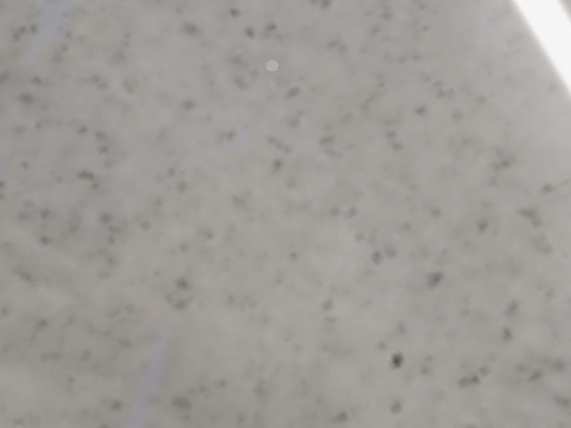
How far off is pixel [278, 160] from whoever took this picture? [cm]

16.6 cm

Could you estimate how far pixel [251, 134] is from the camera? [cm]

16.7 cm

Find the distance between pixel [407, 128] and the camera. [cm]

16.6 cm

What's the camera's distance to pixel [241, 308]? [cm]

15.9 cm

